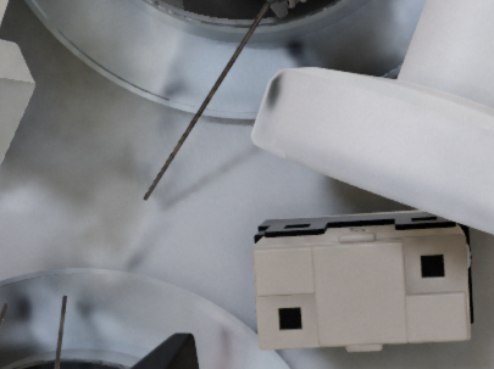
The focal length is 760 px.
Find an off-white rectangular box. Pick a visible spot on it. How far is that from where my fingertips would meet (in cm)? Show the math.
Where the fingertips would meet: at (383, 363), depth ≈ 11.5 cm
Off-white rectangular box: at (304, 297), depth ≈ 14.3 cm
Ahead = object depth − fingertip depth = 14.3 − 11.5 = 2.8 cm
Right of the fingertips ≈ -1.4 cm
Down from the fingertips ≈ -0.6 cm
Straight-line distance = √(ahead² + right² + down²) = √(2.8² + (-1.4)² + (-0.6)²) = 3.2 cm
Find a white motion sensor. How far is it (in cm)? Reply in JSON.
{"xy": [493, 32], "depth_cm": 12.5}
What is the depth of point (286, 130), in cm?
11.7
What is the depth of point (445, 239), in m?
0.140
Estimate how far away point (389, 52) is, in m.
0.168
